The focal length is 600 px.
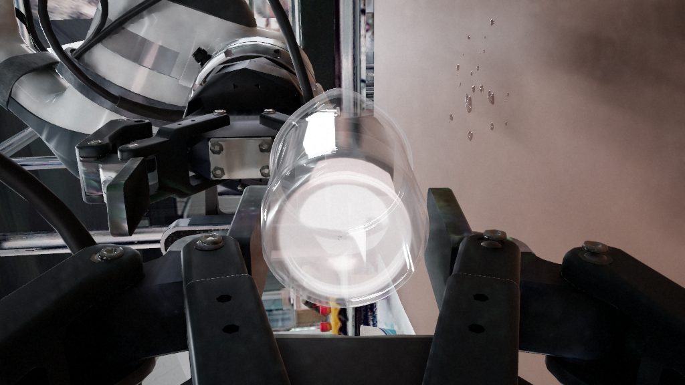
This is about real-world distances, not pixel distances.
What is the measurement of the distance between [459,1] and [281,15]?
47.6 cm

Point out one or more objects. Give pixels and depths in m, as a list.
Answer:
- small clear cup [311, 220]: 0.148 m

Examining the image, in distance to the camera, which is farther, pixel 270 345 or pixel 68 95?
pixel 68 95

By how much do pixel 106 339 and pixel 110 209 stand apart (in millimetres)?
119

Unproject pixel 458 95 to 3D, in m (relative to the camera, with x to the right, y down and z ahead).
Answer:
(0.145, -0.122, 0.757)

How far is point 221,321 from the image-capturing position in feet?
0.292

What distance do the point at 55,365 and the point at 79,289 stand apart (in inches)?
0.51

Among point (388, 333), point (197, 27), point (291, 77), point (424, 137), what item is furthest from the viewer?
point (388, 333)

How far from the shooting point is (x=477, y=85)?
2.251 feet

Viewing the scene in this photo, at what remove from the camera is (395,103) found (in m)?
1.144

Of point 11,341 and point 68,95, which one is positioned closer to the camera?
point 11,341

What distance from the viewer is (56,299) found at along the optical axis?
0.333 feet

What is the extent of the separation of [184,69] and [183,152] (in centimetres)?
18.1

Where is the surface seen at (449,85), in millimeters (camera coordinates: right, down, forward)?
(141, -140, 792)

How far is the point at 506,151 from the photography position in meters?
0.609

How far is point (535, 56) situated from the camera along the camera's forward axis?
532mm

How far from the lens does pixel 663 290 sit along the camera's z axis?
10.5cm

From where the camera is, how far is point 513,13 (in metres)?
0.576
